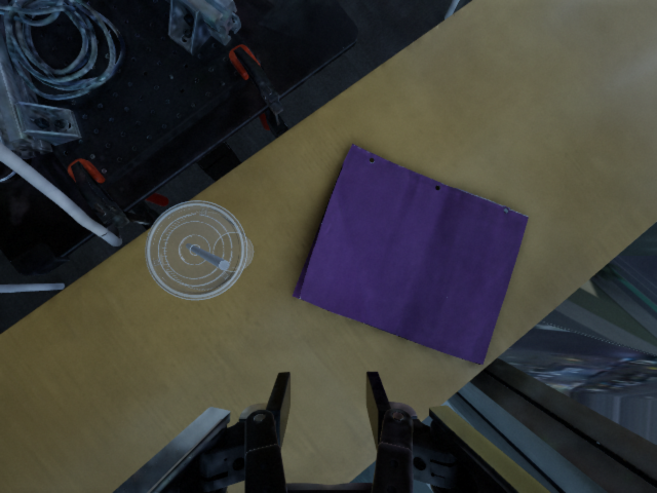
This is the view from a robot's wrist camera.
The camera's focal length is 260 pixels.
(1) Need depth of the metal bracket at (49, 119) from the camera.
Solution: 34.8 centimeters.
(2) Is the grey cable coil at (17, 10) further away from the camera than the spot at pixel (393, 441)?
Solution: Yes.
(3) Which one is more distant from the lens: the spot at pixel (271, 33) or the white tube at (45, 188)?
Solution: The spot at pixel (271, 33).
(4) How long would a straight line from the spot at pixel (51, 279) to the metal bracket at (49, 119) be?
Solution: 106.5 centimeters.
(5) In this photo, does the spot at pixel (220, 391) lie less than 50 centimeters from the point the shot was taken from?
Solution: Yes.
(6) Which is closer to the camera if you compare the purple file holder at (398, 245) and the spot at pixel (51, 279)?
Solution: The purple file holder at (398, 245).
